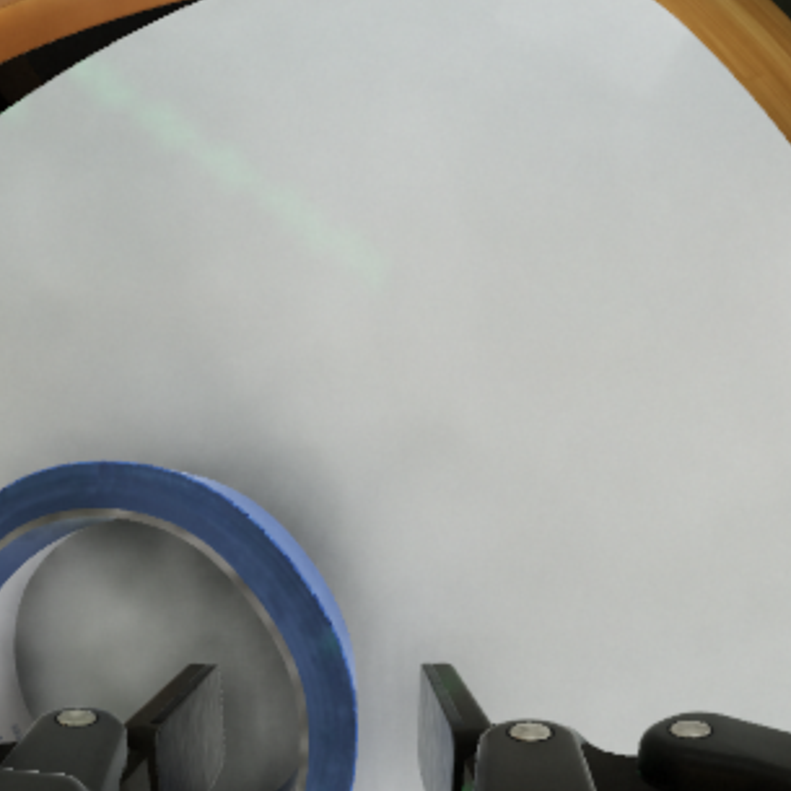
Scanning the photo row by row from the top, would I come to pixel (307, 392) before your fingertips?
yes
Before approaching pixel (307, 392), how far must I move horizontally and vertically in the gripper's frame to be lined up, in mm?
3 to the left; 65 up
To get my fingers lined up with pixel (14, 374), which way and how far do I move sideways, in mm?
79 to the left
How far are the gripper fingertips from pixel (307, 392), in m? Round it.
0.07
